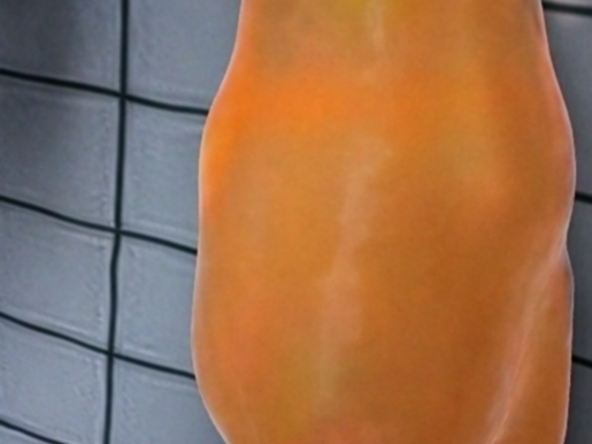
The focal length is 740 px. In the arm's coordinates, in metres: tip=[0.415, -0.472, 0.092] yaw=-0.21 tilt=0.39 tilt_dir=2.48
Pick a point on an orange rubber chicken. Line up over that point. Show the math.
Orange rubber chicken: at (348, 405)
Spot straight below the gripper: (386, 255)
Offset right in the image ≈ -0.004 m
Offset up in the image ≈ -0.022 m
Image right, in the arm's axes = (cos(yaw), sin(yaw)) = (cos(-0.21), sin(-0.21)) = (0.978, -0.208)
Image up, in the arm's axes = (-sin(yaw), cos(yaw)) = (0.208, 0.978)
Move = offset right * image right + offset up * image up = -0.004 * (0.978, -0.208) + (-0.022) * (0.208, 0.978) = (-0.008, -0.021) m
New position = tip + move = (0.415, -0.472) + (-0.008, -0.021) = (0.407, -0.493) m
Distance to move = sqrt((-0.008)^2 + (-0.021)^2) = 0.022 m
Lined up before moving (within 0.02 m)? 0.022 >= 0.02, so no
